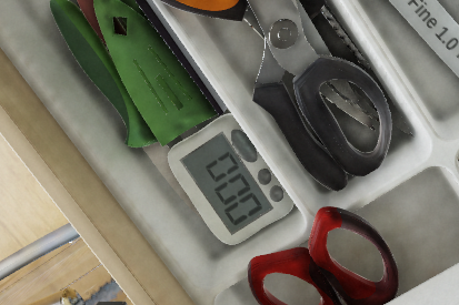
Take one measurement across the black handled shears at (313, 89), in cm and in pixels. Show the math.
Real size: about 13.6 cm
Endpoints: (250, 6), (374, 170)
Apparent size = sqrt((374 - 250)^2 + (170 - 6)^2) = 206 px
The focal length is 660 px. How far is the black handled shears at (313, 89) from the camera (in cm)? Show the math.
Depth = focal length * real size / apparent size = 660 * 13.6 / 206 = 43.6 cm
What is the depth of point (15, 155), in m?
1.275
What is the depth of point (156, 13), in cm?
40.1
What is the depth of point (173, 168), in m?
0.450
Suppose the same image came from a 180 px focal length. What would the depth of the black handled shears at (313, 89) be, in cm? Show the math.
Depth = focal length * real size / apparent size = 180 * 13.6 / 206 = 11.9 cm
